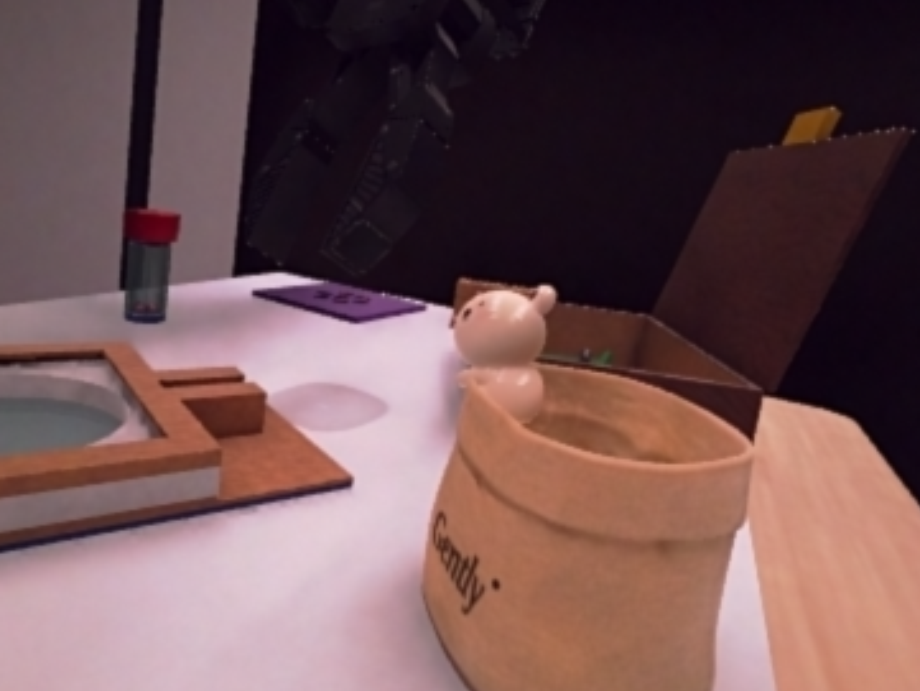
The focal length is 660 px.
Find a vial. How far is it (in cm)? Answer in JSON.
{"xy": [156, 266], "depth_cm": 48.7}
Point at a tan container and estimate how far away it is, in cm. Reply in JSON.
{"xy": [612, 472], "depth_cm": 14.4}
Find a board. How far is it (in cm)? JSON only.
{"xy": [286, 294], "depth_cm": 64.2}
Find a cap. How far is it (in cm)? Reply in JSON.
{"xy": [156, 223], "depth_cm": 47.6}
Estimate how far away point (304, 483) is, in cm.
26.2
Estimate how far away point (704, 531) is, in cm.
14.7
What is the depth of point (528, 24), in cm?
40.8
